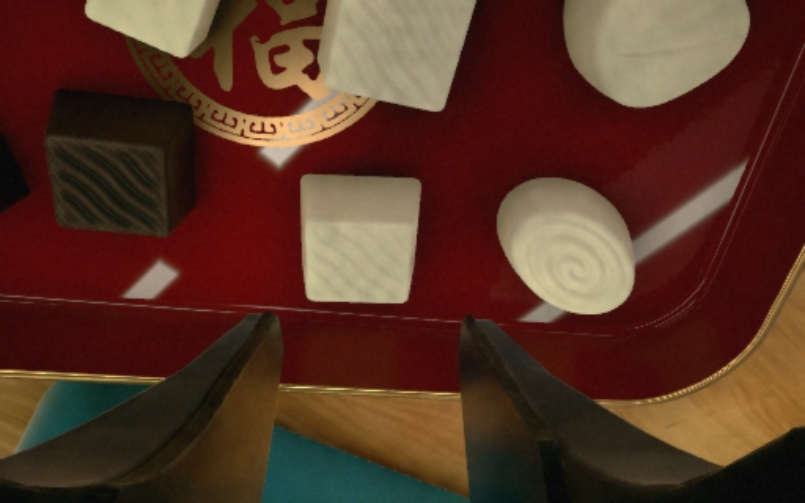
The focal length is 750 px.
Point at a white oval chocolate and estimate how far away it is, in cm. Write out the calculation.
Position in the image: (558, 239)
Opposite edges: (513, 188), (624, 300)
Apparent size = √((624 − 513)² + (300 − 188)²) = 158 px
Physical size ≈ 3.8 cm
Distance = focal length × physical size ÷ apparent size = 750 × 3.8 ÷ 158 = 18.0 cm
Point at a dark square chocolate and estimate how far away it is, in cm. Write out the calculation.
Position in the image: (117, 145)
Opposite edges: (47, 156), (194, 170)
Apparent size = √((194 − 47)² + (170 − 156)²) = 148 px
Physical size ≈ 3.0 cm
Distance = focal length × physical size ÷ apparent size = 750 × 3.0 ÷ 148 = 15.2 cm
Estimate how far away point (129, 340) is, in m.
0.185
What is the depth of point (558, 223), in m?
0.163
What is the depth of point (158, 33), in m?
0.134
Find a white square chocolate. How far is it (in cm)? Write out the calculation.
Position in the image: (370, 231)
Opposite edges: (357, 301), (361, 176)
Apparent size = √((361 − 357)² + (301 − 176)²) = 125 px
Physical size ≈ 2.8 cm
Distance = focal length × physical size ÷ apparent size = 750 × 2.8 ÷ 125 = 16.8 cm
